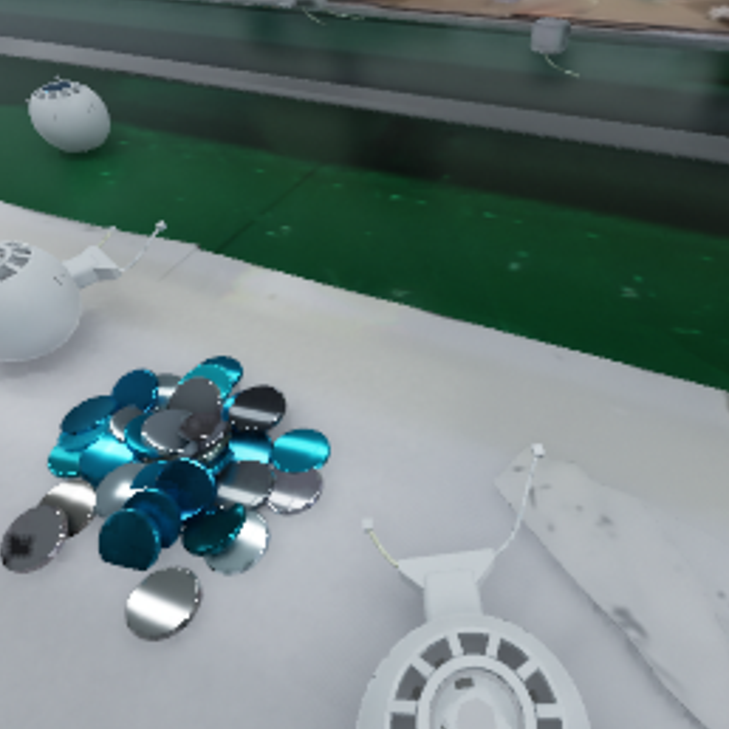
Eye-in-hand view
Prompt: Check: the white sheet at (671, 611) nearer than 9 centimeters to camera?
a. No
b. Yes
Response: a. No

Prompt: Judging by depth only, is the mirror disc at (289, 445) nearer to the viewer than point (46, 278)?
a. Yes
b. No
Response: a. Yes

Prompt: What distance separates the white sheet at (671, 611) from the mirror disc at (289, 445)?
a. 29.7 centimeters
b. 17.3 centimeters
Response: b. 17.3 centimeters

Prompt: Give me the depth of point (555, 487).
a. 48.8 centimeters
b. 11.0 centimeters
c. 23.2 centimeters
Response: c. 23.2 centimeters

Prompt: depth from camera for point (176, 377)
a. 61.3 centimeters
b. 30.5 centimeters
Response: b. 30.5 centimeters

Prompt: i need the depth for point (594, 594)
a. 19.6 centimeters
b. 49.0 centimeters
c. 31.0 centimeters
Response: a. 19.6 centimeters

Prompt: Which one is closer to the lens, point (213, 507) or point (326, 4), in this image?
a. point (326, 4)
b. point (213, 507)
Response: b. point (213, 507)

